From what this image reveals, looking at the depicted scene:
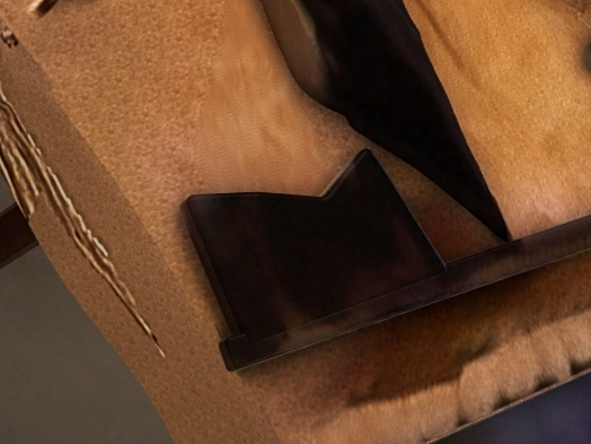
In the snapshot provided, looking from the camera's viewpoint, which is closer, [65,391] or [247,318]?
[247,318]

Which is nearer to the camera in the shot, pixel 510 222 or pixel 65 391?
pixel 510 222

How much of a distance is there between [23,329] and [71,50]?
0.770 m

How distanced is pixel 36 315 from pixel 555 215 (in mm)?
785

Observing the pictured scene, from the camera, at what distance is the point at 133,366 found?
192.4cm

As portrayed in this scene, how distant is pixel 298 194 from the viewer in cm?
179.2

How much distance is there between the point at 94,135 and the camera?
70.04 inches

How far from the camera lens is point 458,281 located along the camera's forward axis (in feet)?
5.971

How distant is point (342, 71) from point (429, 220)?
0.134 meters

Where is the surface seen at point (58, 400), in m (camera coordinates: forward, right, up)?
(2.513, -0.230, -0.172)

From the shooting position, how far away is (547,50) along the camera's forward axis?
190.7 centimetres

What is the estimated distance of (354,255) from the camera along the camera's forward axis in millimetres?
1795

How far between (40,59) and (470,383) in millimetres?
378

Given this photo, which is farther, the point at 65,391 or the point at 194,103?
the point at 65,391

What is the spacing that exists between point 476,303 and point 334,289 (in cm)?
11.9

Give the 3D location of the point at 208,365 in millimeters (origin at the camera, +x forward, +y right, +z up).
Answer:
(1810, -61, -100)

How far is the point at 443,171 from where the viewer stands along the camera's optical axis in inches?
72.37

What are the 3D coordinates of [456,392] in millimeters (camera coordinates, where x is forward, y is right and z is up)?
(1827, 113, -120)

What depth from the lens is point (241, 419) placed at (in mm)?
1812

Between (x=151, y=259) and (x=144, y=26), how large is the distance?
0.534ft

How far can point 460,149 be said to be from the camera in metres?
1.827
